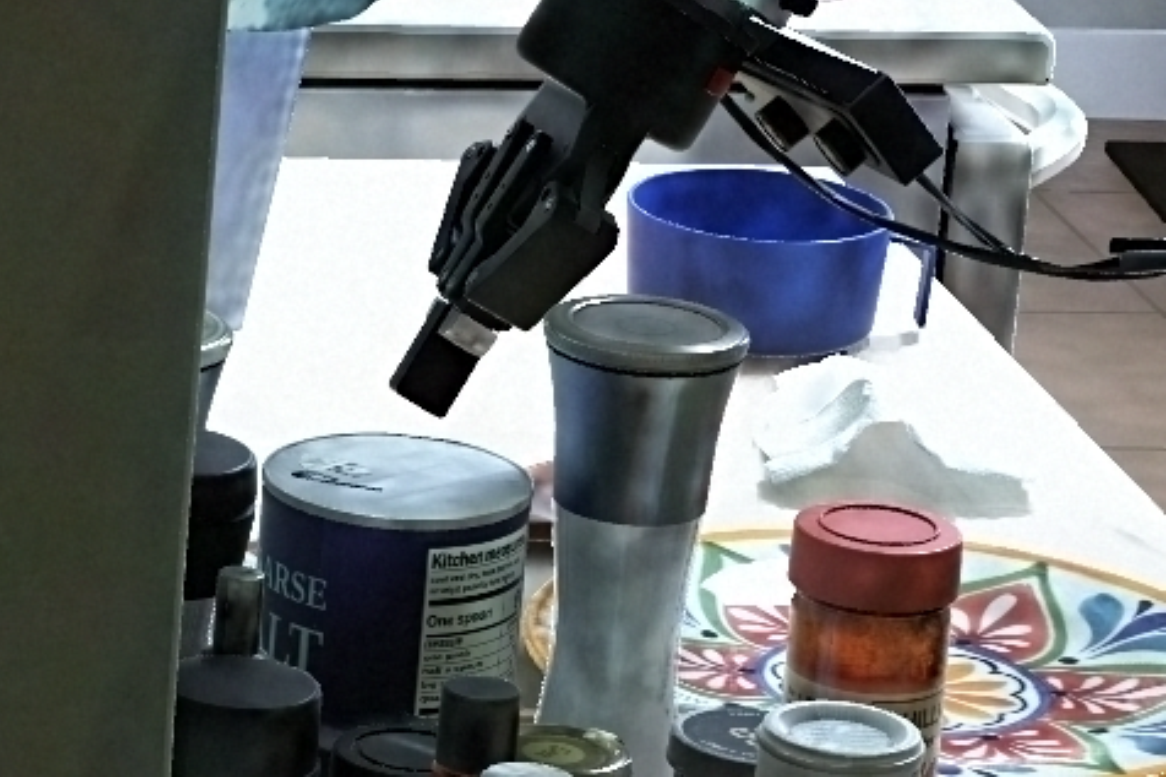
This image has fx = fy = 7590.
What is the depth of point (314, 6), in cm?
270.0
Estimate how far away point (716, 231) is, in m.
3.119
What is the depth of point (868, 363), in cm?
295.9
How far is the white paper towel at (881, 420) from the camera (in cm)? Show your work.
Real size ≈ 10.5 cm
Edges: (755, 420), (1016, 420)
Size in pixels = 1016 - 755 = 261 px
Distance = focal length · real size / size in pixels = 7590 · 10.5 / 261 = 305.3 cm
